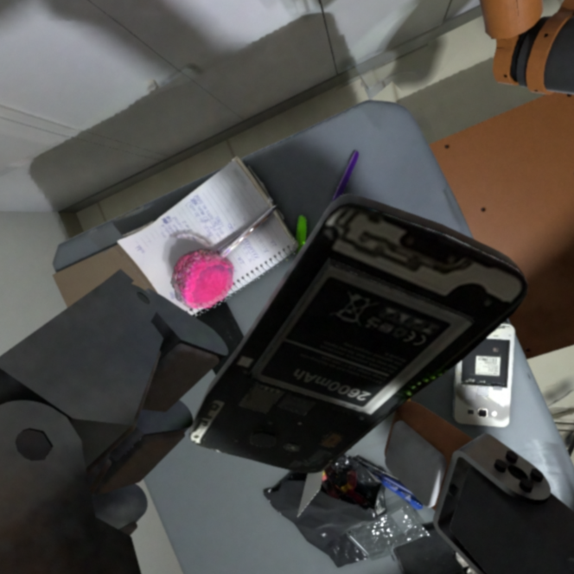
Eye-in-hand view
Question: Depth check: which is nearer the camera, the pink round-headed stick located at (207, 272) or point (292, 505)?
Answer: The pink round-headed stick located at (207, 272)

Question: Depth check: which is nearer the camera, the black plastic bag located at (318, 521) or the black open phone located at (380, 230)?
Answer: The black open phone

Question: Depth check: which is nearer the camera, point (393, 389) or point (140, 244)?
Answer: Point (393, 389)

